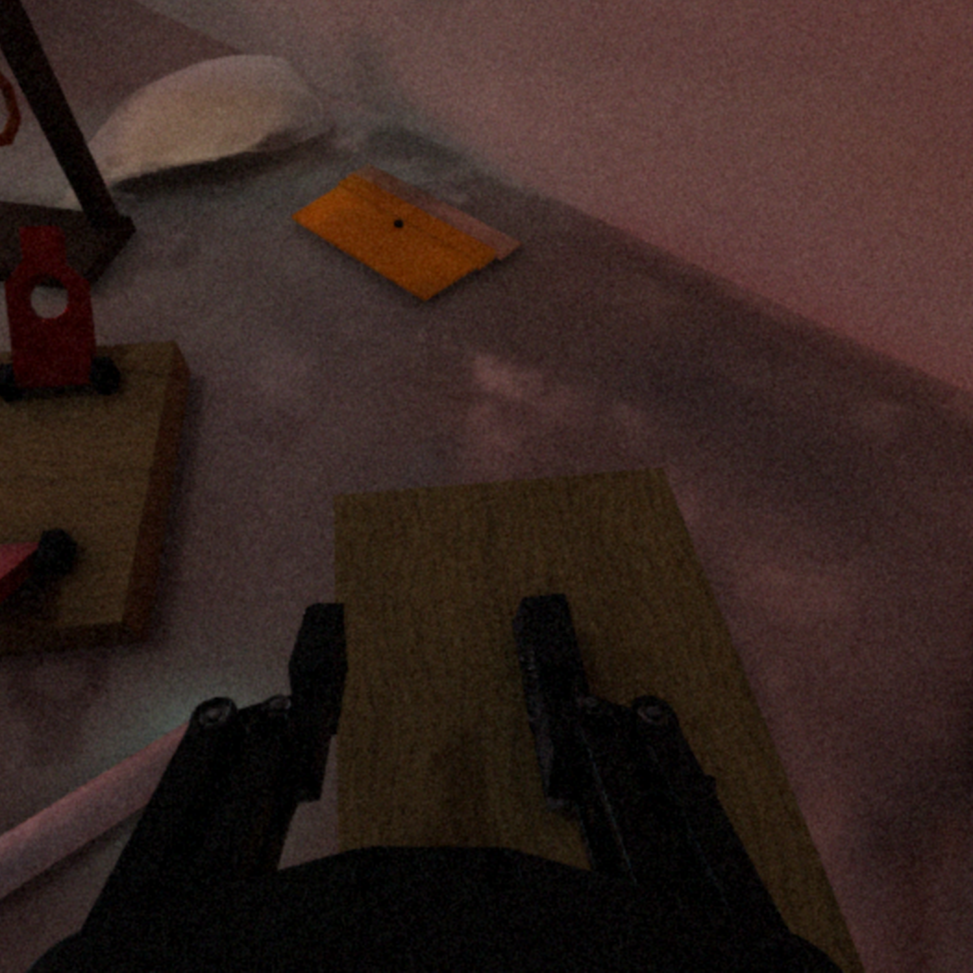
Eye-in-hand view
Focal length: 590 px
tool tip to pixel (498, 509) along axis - 4.1 inches
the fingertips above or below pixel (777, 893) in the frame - above
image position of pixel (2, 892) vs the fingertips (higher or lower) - lower
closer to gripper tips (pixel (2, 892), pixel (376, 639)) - pixel (376, 639)
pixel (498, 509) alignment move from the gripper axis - right: 1.0 inches and down: 1.0 inches
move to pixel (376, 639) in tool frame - left: 0.8 inches, down: 2.0 inches and forward: 2.4 inches
